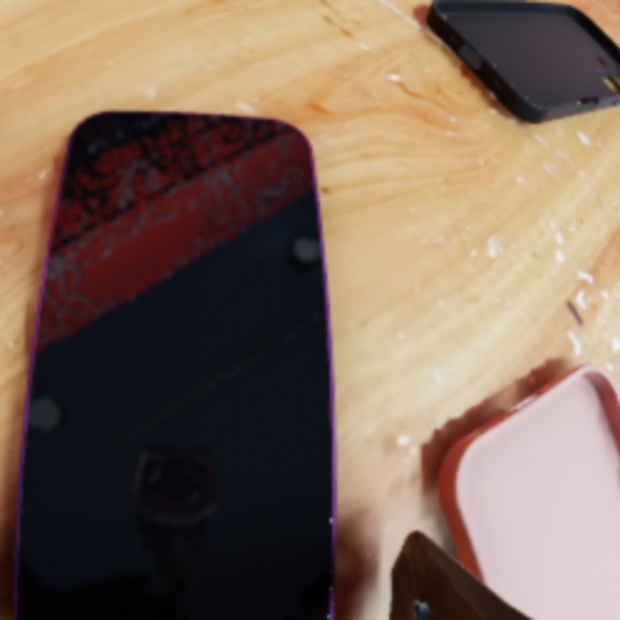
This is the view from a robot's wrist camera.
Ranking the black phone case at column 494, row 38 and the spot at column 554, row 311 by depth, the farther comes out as the black phone case at column 494, row 38.
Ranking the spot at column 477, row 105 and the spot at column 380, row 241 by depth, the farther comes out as the spot at column 477, row 105.
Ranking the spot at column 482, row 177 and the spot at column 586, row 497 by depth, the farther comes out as the spot at column 482, row 177.
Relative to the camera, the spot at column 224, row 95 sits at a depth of 5.9 in.
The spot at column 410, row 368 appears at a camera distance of 5.2 in.
